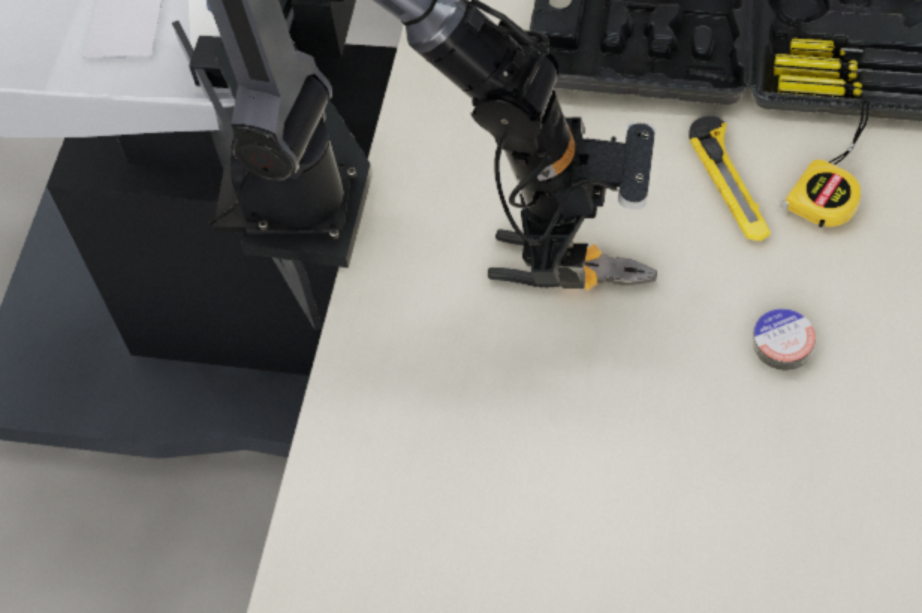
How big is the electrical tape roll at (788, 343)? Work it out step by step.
True span ≈ 5.3 cm
Edges: (753, 340), (815, 340)
Span in pixels = 815 - 753 = 62 px
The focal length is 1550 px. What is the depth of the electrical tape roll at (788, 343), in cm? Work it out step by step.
Depth = focal length × true span / span in pixels = 1550 × 5.3 / 62 = 132.5 cm
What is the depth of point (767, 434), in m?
1.310
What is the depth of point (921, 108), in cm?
147.2
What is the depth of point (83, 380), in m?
2.196
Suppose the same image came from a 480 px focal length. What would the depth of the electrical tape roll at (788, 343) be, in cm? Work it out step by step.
Depth = focal length × true span / span in pixels = 480 × 5.3 / 62 = 41.0 cm
